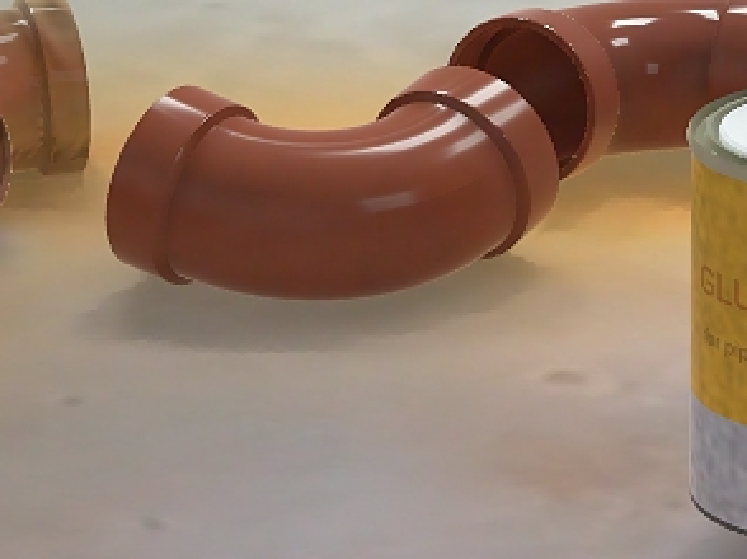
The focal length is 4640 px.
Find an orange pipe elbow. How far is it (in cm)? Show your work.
Pixel: (420, 207)
Edge pixels: (106, 206), (558, 170)
Size in the image = √((558 - 106)² + (206 - 170)²) = 453 px
Physical size ≈ 16.3 cm
Depth = focal length × physical size / size in the image = 4640 × 16.3 / 453 = 167.0 cm
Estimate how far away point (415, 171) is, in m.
1.637
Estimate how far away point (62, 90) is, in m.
1.746
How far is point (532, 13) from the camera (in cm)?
174.1
